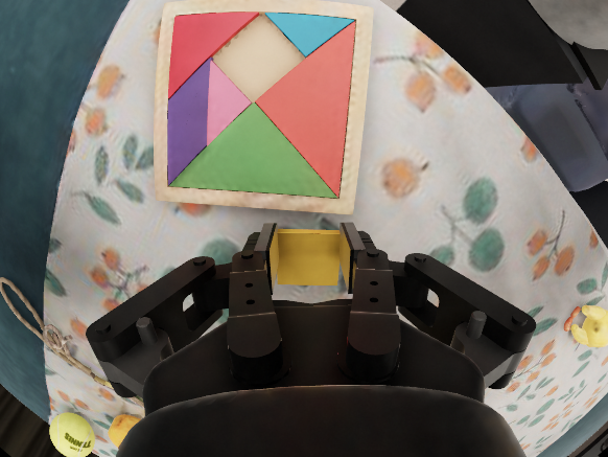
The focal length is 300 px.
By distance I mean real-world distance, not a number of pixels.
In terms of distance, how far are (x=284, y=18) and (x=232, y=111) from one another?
5.8 centimetres

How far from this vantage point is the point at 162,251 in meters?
0.191

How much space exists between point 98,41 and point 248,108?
12.0 centimetres

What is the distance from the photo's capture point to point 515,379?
0.253m

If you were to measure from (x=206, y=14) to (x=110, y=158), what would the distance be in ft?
0.357

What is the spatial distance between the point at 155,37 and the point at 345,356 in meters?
0.189

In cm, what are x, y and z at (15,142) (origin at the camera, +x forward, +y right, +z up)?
(16.1, -23.7, 6.4)

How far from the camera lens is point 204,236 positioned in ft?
0.614

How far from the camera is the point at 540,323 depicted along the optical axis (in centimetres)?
22.3

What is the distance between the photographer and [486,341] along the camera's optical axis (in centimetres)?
7.6

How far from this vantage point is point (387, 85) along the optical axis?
154mm

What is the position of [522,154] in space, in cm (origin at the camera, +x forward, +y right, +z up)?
(16.6, 15.0, 4.9)

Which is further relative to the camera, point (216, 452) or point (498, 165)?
point (498, 165)

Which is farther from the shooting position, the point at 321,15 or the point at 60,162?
the point at 60,162

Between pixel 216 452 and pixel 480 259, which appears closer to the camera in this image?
pixel 216 452

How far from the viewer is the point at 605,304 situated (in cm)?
22.4

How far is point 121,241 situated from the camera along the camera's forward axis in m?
0.189
